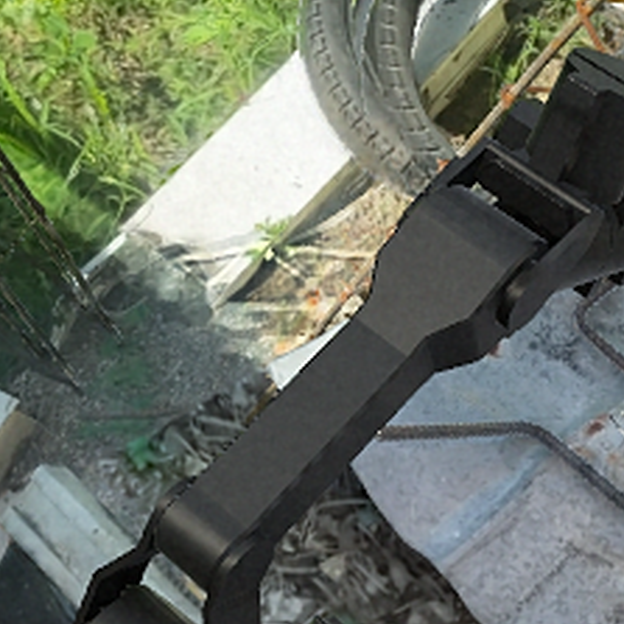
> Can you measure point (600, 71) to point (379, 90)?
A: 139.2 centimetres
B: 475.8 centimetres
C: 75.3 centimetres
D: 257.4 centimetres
A: 139.2 centimetres
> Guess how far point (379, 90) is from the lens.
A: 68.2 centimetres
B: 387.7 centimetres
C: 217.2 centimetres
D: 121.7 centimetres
C: 217.2 centimetres
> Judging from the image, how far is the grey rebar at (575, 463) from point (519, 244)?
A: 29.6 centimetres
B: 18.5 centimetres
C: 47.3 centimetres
C: 47.3 centimetres
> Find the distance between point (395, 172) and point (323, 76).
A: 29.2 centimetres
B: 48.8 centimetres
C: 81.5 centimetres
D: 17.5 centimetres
D: 17.5 centimetres
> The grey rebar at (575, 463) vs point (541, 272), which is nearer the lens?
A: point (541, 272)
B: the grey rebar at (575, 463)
A: point (541, 272)
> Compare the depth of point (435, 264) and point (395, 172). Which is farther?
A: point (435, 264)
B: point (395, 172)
B: point (395, 172)
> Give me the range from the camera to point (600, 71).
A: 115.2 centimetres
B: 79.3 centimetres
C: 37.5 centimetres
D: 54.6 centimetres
B: 79.3 centimetres
